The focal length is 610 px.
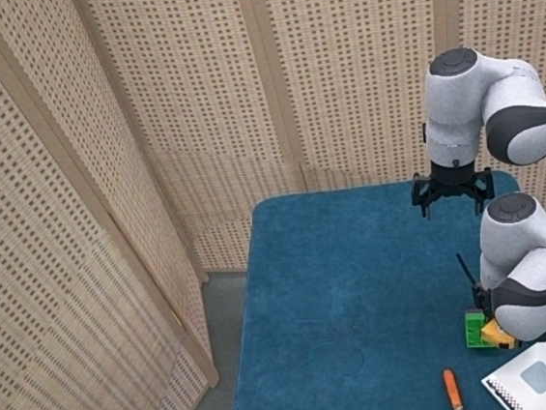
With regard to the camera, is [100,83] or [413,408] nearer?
[413,408]

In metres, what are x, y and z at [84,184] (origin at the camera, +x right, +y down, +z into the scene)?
(-0.438, -0.047, 1.506)

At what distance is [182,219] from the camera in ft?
7.561

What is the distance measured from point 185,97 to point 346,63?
1.631ft

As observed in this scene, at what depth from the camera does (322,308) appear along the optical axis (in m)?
1.411

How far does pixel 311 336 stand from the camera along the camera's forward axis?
4.487 ft

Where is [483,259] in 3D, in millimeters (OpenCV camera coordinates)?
(330, 85, 923)

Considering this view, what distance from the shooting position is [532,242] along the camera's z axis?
82.8 centimetres

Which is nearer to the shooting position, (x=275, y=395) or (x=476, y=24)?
(x=275, y=395)

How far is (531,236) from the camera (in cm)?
82.1

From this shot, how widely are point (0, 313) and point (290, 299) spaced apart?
63.1cm

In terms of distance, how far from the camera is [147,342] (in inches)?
72.26

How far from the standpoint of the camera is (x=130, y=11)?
1728 mm

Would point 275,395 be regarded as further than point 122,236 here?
No

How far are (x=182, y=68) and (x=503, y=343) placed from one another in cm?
119.9

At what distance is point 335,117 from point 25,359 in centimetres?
105.9

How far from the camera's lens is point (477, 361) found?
122.3cm
